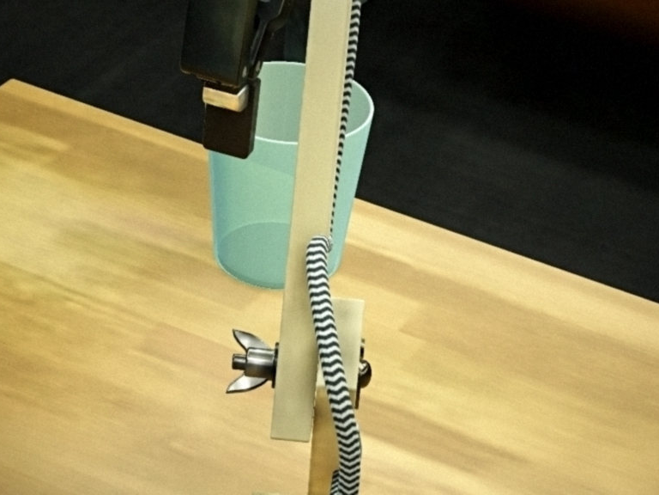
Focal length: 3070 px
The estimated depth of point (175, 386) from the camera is 1.3 m.
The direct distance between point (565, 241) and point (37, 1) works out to 0.7 m.
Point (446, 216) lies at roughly 2.9 m from the camera.
